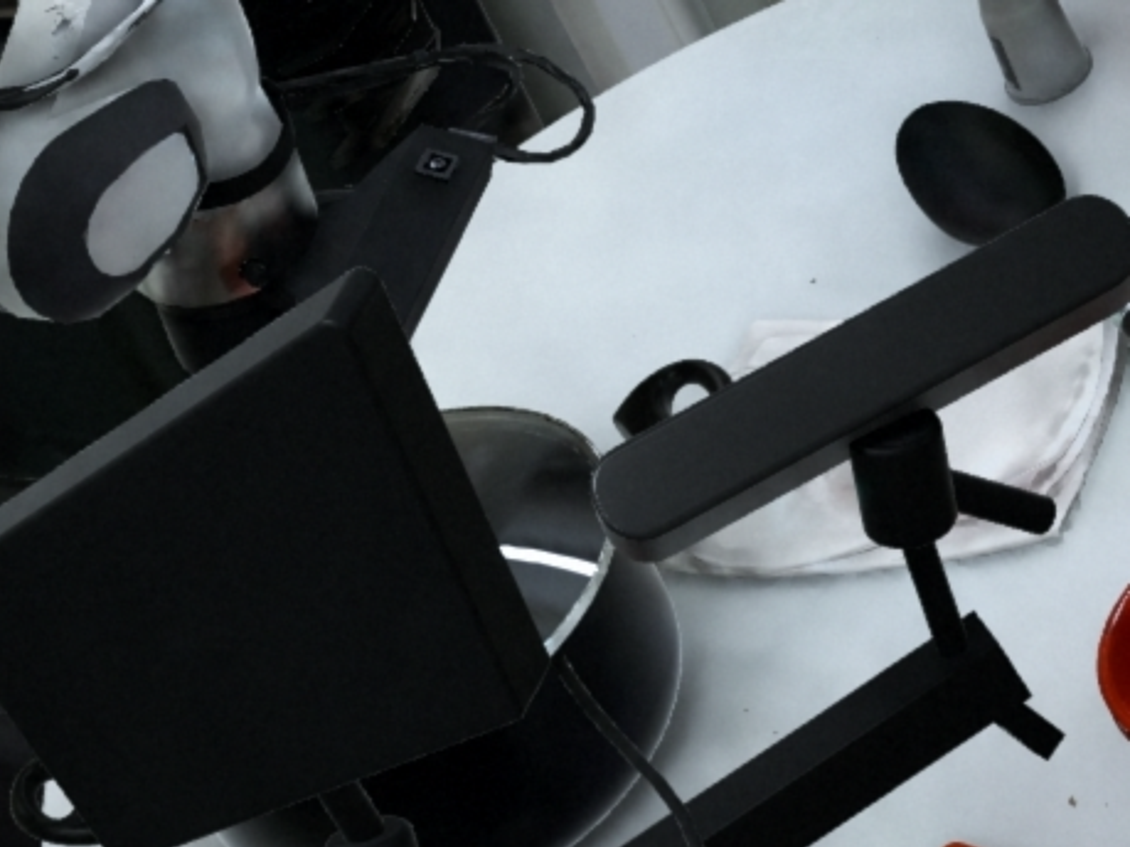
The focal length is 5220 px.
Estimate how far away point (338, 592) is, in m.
1.370
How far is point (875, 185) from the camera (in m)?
2.660
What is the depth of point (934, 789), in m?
2.298
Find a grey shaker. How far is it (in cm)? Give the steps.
Position in the image: (1054, 65)
Endpoints: (997, 57), (1075, 30)
Apparent size = √((1075 − 997)² + (57 − 30)²) = 83 px
True size ≈ 4.2 cm
Distance = focal length × true size / apparent size = 5220 × 4.2 / 83 = 264.1 cm
